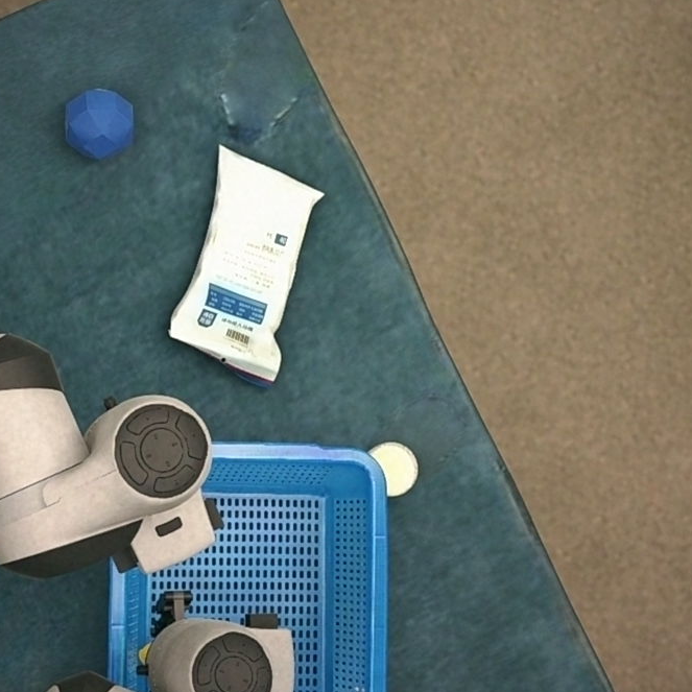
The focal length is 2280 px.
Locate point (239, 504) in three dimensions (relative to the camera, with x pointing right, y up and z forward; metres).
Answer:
(-0.106, -0.159, 2.281)

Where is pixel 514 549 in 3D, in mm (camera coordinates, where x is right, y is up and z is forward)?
(172, -208, 2332)

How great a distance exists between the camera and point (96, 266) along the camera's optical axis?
2279 mm

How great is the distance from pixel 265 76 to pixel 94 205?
8.67 inches

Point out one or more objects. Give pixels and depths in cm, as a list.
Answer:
- blue faceted ball [99, 138]: 222.9 cm
- blue basket [358, 477]: 222.6 cm
- white packet [239, 230]: 228.1 cm

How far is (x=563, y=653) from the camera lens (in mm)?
2332

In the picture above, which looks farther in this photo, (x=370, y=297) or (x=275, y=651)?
(x=370, y=297)

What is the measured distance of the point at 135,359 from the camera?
7.474 feet

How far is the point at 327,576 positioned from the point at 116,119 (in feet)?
1.642

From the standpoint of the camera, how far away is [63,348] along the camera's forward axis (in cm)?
226.6

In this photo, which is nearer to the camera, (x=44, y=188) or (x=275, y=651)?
(x=275, y=651)

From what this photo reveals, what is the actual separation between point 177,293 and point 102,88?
22.0 centimetres

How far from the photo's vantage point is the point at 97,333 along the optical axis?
2.273m

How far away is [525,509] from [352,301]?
0.278 metres

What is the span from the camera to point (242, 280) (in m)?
2.276

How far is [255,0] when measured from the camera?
2.332 m

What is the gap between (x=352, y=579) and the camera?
2299mm
